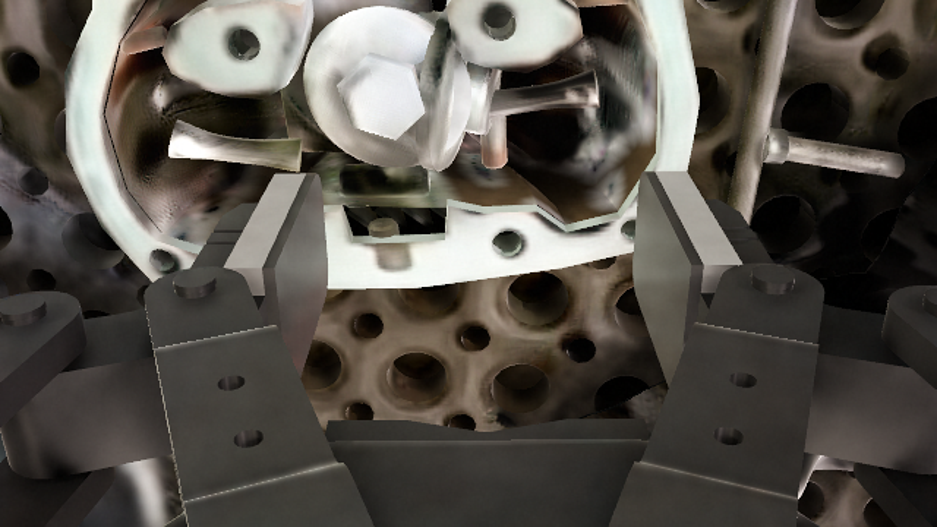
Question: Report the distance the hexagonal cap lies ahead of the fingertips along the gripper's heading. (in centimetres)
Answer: Estimated 7.5 centimeters.

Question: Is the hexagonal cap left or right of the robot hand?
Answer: The answer is left.

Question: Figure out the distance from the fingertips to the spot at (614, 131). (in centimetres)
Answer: Distance is 10.8 centimeters.

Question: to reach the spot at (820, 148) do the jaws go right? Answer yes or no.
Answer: yes

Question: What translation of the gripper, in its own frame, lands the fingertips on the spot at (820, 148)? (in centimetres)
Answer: Measured from the fingertips in the gripper's frame, the spot at (820, 148) lies 10.0 centimeters to the right, 2.7 centimeters down and 12.0 centimeters forward.

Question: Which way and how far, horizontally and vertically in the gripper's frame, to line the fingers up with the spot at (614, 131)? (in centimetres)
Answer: To center the spot at (614, 131) on the tool axis, the gripper moves 3.7 centimeters to the right and 1.6 centimeters down.

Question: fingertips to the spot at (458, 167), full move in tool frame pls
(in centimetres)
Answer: The hand-frame displacement from the fingertips to the spot at (458, 167) is 0.5 centimeters to the left, 2.9 centimeters down and 10.7 centimeters forward.

